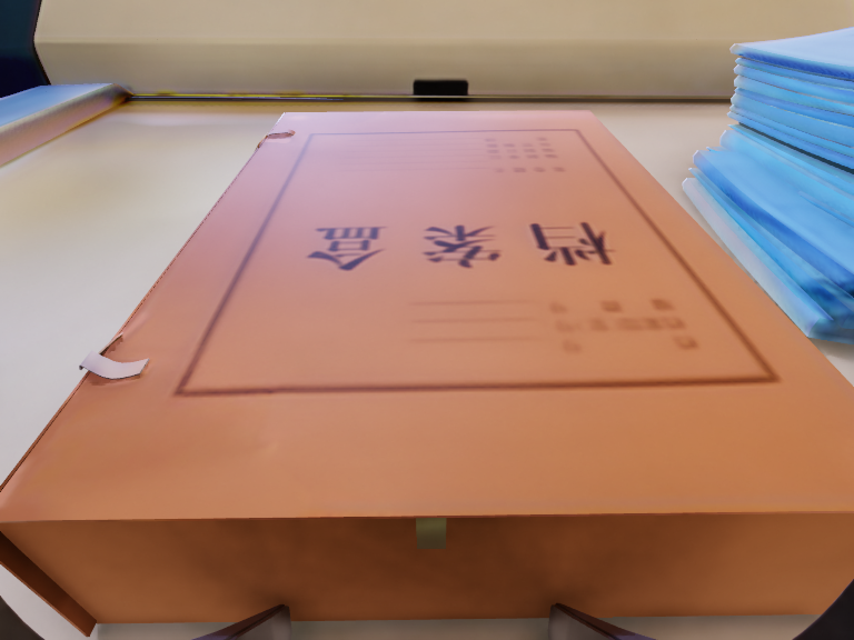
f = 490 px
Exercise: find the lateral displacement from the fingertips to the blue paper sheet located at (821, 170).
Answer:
25.7 cm right
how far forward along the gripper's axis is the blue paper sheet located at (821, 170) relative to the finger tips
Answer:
22.3 cm
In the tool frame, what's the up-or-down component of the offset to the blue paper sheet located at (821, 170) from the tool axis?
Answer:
10.9 cm up
